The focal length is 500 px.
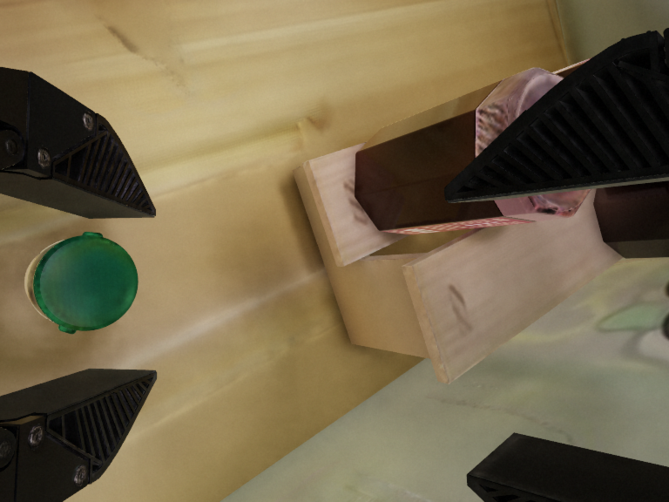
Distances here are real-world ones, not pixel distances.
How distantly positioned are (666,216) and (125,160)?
0.305 m

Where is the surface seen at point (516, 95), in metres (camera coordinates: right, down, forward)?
(0.077, -0.066, 0.217)

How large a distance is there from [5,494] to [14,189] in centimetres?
7.8

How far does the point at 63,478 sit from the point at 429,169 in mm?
198

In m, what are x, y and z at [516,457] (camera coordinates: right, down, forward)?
(0.044, 0.050, 0.124)

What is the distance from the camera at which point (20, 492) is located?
0.112m

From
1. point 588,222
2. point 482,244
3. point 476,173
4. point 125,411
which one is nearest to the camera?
point 476,173

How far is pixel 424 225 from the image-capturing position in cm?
28.1

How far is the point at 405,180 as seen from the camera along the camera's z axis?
0.876 ft

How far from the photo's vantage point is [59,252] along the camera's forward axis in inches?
6.76

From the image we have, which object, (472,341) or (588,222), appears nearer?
(472,341)

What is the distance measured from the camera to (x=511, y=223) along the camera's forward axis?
0.260 m

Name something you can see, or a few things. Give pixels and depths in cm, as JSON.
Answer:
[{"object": "dark jam jar", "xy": [422, 141], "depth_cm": 25.8}]

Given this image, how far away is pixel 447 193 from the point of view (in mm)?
116

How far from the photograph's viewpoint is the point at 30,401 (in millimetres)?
134

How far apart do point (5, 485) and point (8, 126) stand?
8.0cm

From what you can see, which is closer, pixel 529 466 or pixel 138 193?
pixel 529 466

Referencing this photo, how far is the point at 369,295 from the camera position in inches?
12.76
